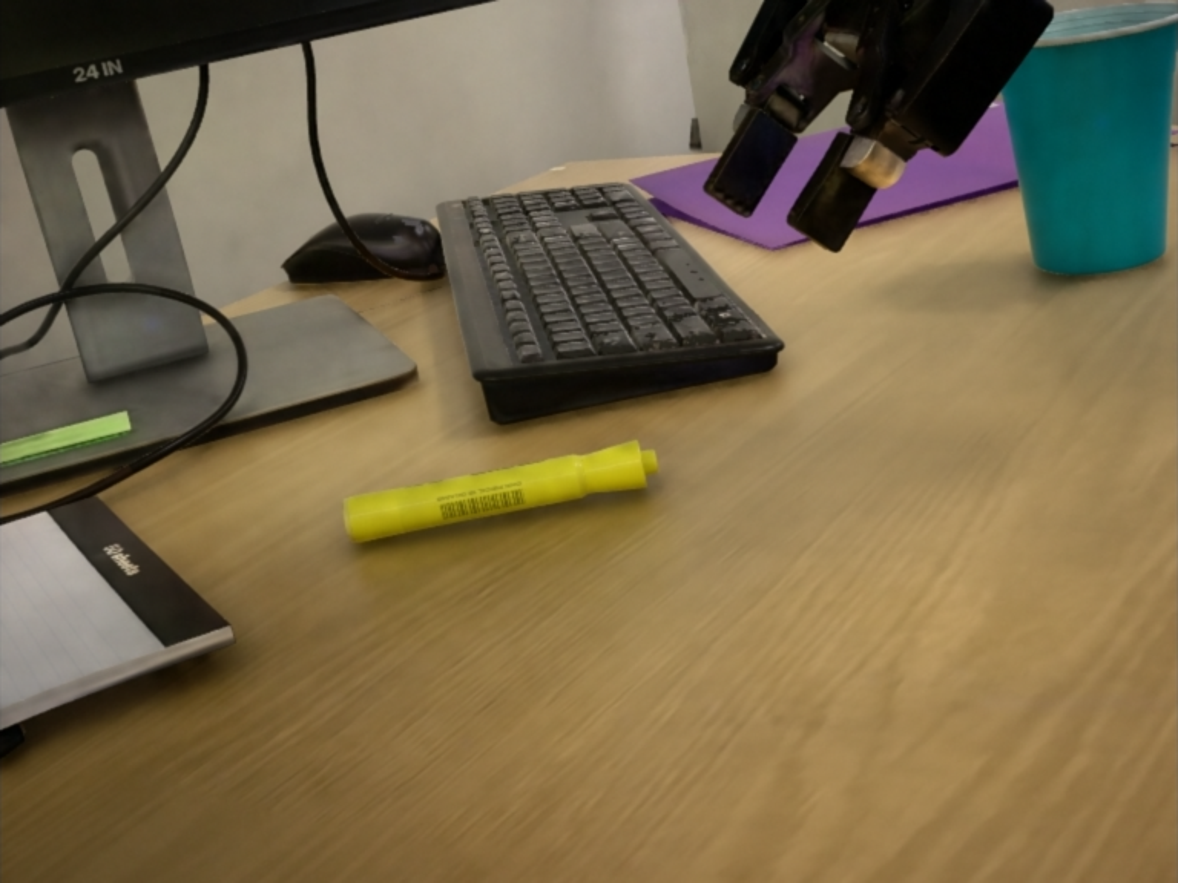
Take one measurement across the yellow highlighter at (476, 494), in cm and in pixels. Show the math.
Actual size ≈ 9.2 cm
Endpoints: (345, 521), (584, 473)
Size in the image = √((584 - 345)² + (521 - 473)²) = 244 px
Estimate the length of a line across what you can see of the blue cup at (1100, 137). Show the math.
Actual size ≈ 7.3 cm
Endpoints: (1011, 137), (1170, 137)
Size in the image = 1170 - 1011 = 159 px
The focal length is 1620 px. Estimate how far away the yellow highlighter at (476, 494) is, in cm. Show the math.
Depth = focal length × actual size / size in the image = 1620 × 9.2 / 244 = 61.1 cm
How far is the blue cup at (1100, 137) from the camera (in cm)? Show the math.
Depth = focal length × actual size / size in the image = 1620 × 7.3 / 159 = 74.4 cm
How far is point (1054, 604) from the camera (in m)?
0.479
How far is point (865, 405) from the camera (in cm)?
67.1
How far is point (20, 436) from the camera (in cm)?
81.7
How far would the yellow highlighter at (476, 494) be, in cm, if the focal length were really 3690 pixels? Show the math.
Depth = focal length × actual size / size in the image = 3690 × 9.2 / 244 = 139.1 cm
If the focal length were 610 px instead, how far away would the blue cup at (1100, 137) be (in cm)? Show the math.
Depth = focal length × actual size / size in the image = 610 × 7.3 / 159 = 28.0 cm
